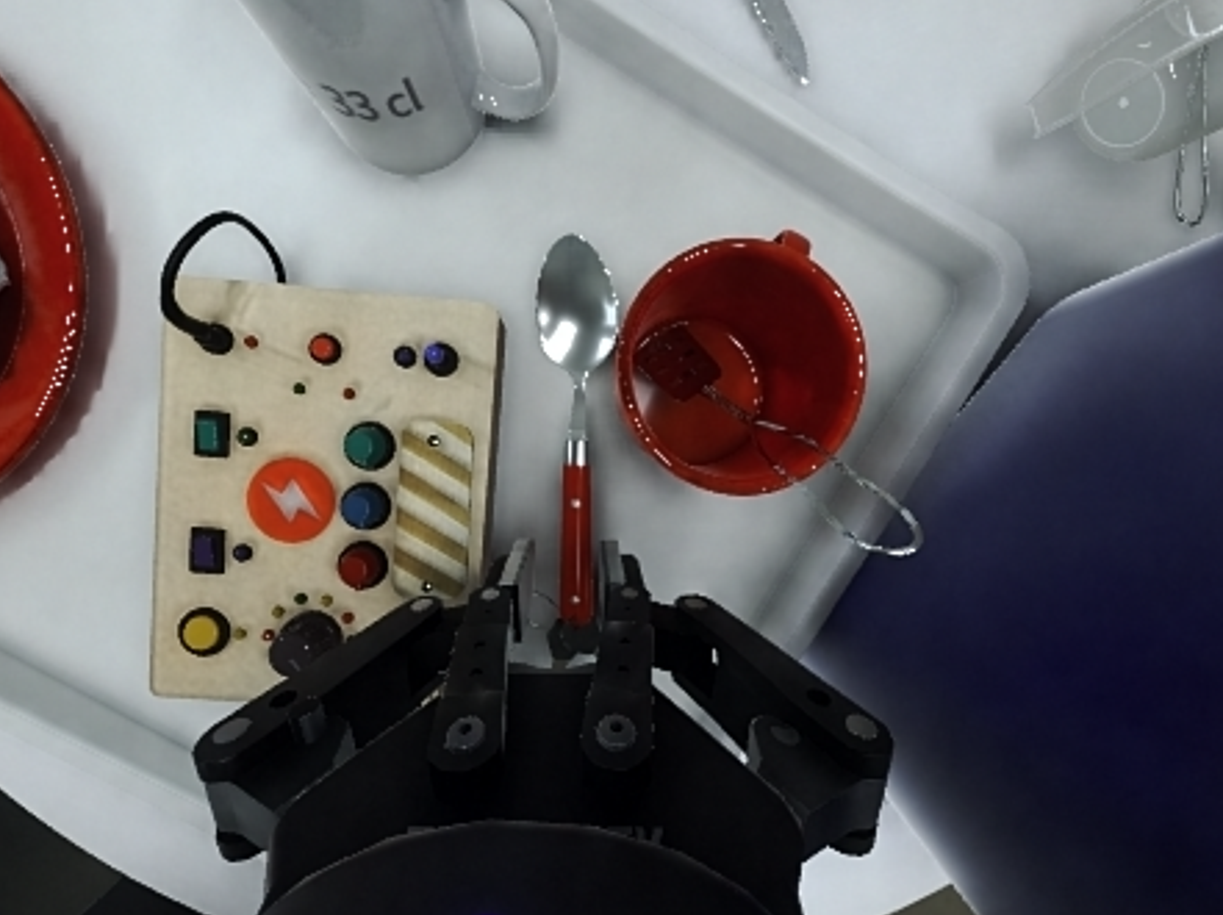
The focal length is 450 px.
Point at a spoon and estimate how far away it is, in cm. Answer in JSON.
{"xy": [572, 303], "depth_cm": 22.5}
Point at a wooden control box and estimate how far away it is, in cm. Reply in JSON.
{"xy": [311, 486], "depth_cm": 20.6}
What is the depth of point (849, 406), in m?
0.163
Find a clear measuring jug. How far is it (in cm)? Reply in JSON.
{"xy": [1174, 48], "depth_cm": 17.6}
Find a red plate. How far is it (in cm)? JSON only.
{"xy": [45, 325], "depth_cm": 21.0}
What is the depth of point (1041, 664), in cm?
12.6
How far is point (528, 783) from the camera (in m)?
0.076
